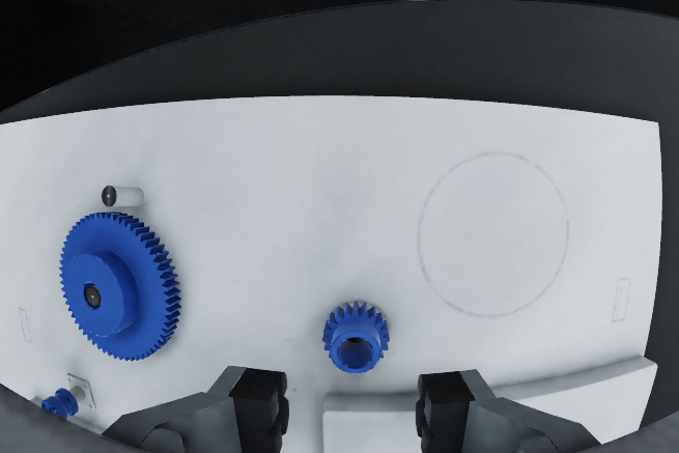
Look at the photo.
- the small blue gear at pixel x=354, y=322 forward distance from tips along the approach axis: 3 centimeters
- gripper advance needed to reach the big blue gear at pixel x=114, y=270: 2 centimeters
- the big blue gear at pixel x=114, y=270 left-right relation to gripper: left
- the surface at x=13, y=182 left or right of hand: left
- planar gripper move to the small blue gear at pixel x=354, y=322: right by 0 centimeters; up by 1 centimeter
